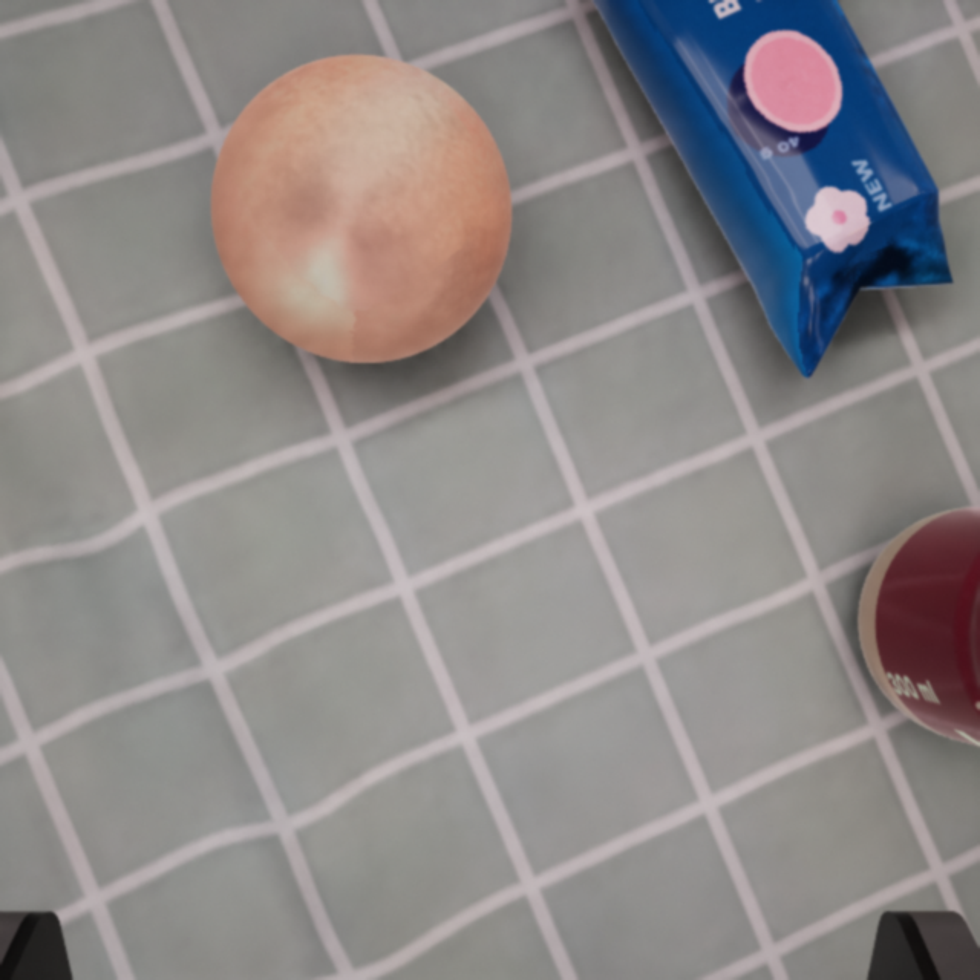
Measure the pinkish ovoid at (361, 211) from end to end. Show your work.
Real size: about 5.9 cm
Opposite edges: (361, 55), (361, 362)
Apparent size = 362 - 55 = 307 px
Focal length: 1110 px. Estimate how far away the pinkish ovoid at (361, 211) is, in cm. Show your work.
Depth = focal length * real size / apparent size = 1110 * 5.9 / 307 = 21.3 cm
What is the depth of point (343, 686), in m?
0.258
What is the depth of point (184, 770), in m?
0.251
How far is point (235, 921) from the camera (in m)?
0.252
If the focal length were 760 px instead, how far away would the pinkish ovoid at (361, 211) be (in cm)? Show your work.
Depth = focal length * real size / apparent size = 760 * 5.9 / 307 = 14.6 cm
